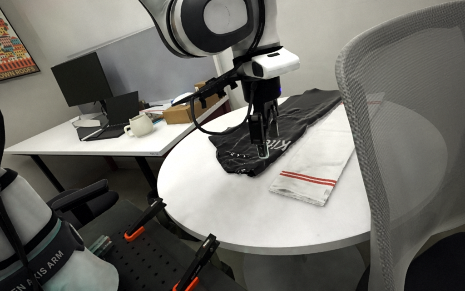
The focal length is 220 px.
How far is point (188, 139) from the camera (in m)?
1.009
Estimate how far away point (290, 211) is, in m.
0.494
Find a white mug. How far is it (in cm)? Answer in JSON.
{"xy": [141, 127], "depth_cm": 120.3}
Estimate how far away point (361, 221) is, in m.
0.428
